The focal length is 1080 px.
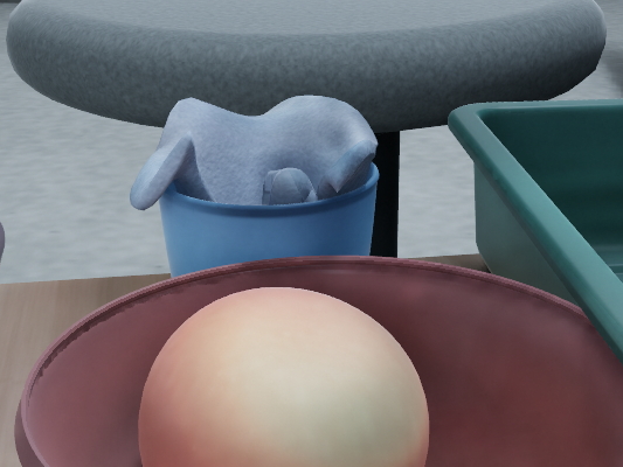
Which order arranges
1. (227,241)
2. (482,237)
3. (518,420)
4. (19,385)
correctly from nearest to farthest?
(518,420) → (227,241) → (19,385) → (482,237)

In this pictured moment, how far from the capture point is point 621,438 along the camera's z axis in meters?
0.254

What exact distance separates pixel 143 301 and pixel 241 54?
13.47 inches

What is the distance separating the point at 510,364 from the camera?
301 millimetres

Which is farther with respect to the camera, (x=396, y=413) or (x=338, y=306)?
(x=338, y=306)

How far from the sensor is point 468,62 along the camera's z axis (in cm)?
64.0

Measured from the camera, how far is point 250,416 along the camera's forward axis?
0.797ft

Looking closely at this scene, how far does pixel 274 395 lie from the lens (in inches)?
9.64

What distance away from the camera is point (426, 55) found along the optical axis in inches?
24.74

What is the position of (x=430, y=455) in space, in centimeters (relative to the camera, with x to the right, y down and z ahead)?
(3.4, 6.3, 30.9)

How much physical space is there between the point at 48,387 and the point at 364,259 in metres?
0.103

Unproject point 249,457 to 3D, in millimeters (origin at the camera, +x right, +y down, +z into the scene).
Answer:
(-14, 50, 242)

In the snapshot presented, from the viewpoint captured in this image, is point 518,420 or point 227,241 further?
point 227,241

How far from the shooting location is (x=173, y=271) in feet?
1.130

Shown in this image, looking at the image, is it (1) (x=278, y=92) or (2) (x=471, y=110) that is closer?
(2) (x=471, y=110)

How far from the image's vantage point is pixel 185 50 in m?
0.629

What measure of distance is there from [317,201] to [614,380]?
0.100 m

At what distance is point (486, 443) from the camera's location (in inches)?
11.90

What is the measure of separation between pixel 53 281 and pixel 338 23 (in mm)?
280

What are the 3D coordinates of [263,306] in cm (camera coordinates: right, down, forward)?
(-1.2, 1.8, 26.9)

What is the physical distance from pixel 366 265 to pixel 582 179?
18.9 cm

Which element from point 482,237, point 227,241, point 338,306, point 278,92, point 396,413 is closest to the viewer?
point 396,413
